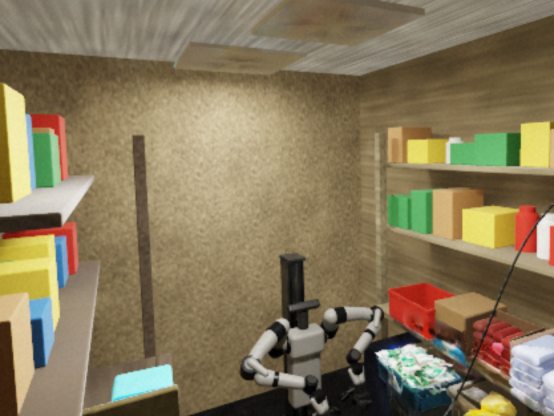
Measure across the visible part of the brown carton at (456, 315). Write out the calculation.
Physical size ≈ 29.6 cm
Endpoints: (440, 342), (471, 292)
Size in the image = sqrt((471 - 440)^2 + (342 - 292)^2) = 59 px
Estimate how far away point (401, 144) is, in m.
2.371
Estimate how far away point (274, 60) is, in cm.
228.5
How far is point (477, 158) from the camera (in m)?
1.892
